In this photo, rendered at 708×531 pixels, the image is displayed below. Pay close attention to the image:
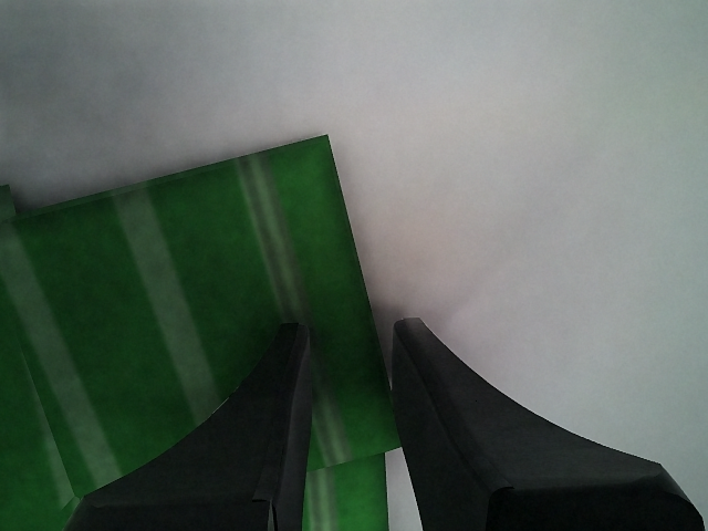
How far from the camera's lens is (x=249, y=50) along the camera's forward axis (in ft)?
0.367

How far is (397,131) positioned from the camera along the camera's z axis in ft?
0.399

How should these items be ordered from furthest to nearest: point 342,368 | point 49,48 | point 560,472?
point 342,368, point 49,48, point 560,472

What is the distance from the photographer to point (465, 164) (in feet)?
0.414

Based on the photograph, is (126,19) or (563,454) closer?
(563,454)

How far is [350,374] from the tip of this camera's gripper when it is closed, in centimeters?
0.5

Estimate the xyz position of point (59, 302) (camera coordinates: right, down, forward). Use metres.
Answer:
(-0.062, 0.008, 0.112)

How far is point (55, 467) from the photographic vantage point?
12.1cm

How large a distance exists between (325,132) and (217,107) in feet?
0.078

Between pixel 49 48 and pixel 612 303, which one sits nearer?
pixel 49 48

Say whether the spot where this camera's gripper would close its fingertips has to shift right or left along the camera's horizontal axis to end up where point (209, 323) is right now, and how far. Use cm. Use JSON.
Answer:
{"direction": "left", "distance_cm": 3.2}

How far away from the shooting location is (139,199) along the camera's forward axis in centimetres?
11.0

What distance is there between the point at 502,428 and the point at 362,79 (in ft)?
0.259

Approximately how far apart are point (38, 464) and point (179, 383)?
0.118 ft

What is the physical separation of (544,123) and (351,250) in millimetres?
56

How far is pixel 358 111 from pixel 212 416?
7.2cm

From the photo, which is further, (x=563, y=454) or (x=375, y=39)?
(x=375, y=39)

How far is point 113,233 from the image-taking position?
0.111 metres

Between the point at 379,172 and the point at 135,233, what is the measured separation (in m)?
0.055

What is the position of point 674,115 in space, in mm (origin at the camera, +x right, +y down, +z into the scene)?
(80, -37, 133)

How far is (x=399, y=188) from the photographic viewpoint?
0.410 ft

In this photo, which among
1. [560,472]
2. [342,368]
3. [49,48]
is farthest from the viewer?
[342,368]

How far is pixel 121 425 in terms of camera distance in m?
0.121

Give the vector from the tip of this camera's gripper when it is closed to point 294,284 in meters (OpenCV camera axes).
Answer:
(-0.013, -0.017, -0.005)

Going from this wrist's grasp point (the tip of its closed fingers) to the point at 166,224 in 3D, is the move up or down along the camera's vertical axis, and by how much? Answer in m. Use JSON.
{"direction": "up", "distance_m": 0.030}

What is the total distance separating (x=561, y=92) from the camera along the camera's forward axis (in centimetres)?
12.6

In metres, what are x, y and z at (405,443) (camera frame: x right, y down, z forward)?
(0.011, 0.038, 0.114)
